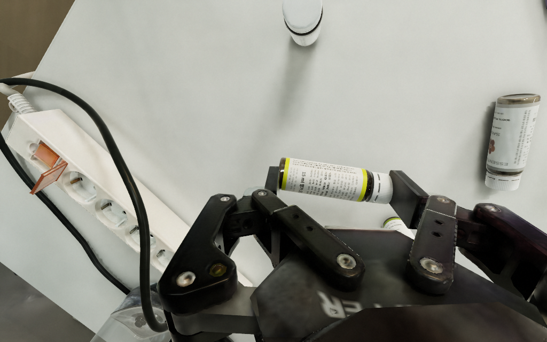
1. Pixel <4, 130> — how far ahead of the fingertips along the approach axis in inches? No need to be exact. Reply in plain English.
Around 4 in to go.
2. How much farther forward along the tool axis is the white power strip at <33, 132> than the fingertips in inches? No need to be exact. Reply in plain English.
2 in more.
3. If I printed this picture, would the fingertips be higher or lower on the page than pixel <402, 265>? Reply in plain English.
The fingertips are higher in the picture.
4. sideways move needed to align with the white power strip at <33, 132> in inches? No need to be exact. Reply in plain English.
About 11 in to the left.
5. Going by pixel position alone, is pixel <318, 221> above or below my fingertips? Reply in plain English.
In the 2D image, pixel <318, 221> is below the fingertips.
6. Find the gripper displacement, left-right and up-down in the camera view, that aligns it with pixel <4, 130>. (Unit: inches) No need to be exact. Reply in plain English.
Move 15 in to the left and 0 in up.
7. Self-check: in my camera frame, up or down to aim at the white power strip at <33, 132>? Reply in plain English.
I'd say up.
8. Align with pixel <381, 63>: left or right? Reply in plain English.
right
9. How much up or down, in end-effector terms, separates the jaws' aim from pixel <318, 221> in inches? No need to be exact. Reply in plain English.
I'd say 4 in down.
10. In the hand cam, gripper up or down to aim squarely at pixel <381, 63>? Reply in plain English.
Up, in its own frame.
